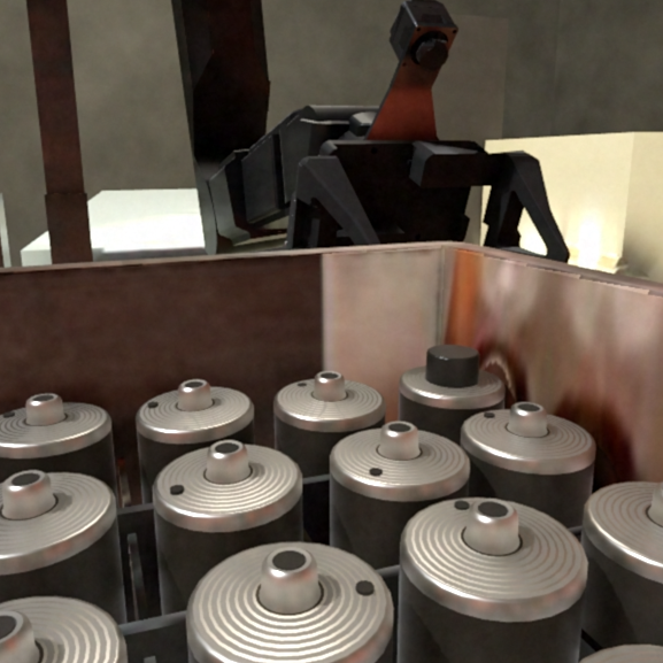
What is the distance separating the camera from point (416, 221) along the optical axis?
0.404m

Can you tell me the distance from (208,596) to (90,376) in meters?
0.123

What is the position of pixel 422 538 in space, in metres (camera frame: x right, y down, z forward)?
(0.017, 0.039, 0.124)

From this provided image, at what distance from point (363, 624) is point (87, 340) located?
0.467 feet

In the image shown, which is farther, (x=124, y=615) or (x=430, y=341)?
(x=430, y=341)

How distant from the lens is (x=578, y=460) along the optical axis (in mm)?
157

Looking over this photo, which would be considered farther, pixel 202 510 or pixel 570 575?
pixel 202 510

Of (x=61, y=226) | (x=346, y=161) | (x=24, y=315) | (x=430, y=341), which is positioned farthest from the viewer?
(x=61, y=226)

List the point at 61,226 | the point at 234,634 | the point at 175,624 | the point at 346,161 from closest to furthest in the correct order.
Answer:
1. the point at 234,634
2. the point at 175,624
3. the point at 346,161
4. the point at 61,226

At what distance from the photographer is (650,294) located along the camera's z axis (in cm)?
15.6

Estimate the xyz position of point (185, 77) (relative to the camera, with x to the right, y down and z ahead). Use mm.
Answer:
(-156, -273, 683)

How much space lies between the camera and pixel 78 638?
0.098 metres

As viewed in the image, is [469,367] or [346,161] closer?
[469,367]

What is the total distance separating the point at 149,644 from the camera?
12.4 cm

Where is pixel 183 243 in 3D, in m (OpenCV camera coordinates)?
(-0.275, -0.164, 1.186)

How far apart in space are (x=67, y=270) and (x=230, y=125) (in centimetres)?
55.3

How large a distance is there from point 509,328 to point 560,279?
0.094 feet

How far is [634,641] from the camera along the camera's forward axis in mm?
122

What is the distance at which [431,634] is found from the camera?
0.115 metres

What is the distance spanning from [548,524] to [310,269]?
0.126 metres

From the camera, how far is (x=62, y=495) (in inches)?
5.43

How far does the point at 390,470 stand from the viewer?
0.490ft
